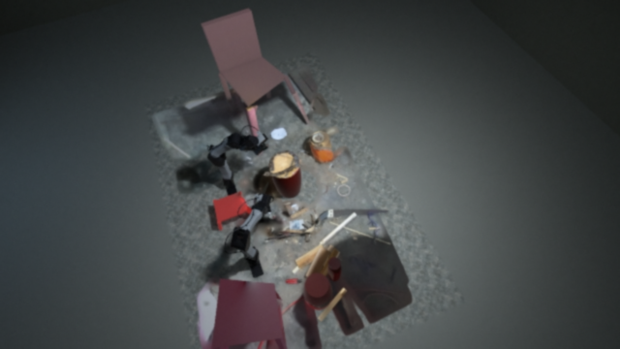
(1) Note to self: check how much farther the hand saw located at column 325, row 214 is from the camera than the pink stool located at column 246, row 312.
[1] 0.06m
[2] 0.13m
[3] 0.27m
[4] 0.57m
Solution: [4] 0.57m
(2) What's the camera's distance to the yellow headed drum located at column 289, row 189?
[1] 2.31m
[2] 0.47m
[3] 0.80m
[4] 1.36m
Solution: [1] 2.31m
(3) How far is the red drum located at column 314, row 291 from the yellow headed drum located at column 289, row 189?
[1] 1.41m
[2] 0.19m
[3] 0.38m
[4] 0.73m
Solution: [4] 0.73m
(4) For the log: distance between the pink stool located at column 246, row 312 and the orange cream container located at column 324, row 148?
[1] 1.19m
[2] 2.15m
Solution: [1] 1.19m
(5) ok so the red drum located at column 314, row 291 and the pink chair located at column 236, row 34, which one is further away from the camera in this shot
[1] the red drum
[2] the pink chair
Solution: [2] the pink chair
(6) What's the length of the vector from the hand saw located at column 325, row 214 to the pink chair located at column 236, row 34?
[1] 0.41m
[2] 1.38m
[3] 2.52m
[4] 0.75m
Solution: [2] 1.38m
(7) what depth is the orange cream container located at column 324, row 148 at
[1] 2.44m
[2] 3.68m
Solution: [1] 2.44m
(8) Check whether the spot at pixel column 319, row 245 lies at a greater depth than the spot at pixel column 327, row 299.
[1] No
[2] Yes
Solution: [2] Yes
